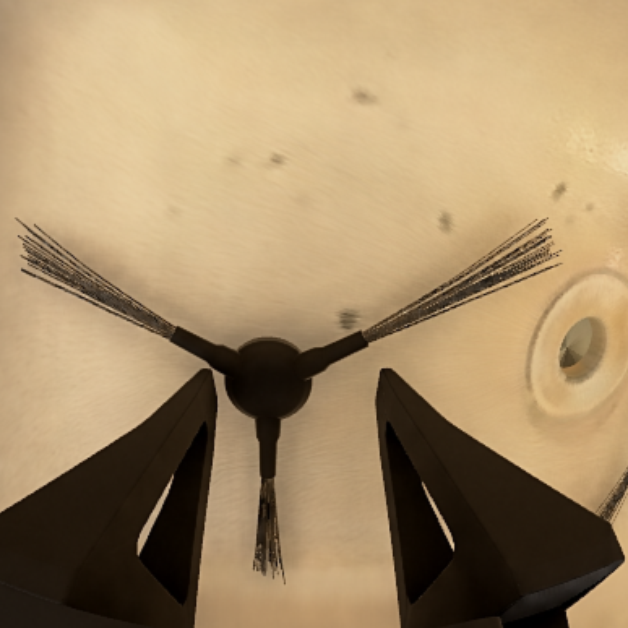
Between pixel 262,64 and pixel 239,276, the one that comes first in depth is pixel 262,64.
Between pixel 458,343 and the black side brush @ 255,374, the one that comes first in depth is the black side brush @ 255,374.
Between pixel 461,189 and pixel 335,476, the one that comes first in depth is pixel 461,189.
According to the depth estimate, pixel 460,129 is 106 mm from the camera.
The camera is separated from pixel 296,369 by 113 mm.
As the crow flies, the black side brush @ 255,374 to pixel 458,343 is 70 mm.
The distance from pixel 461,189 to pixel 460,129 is 19 mm.
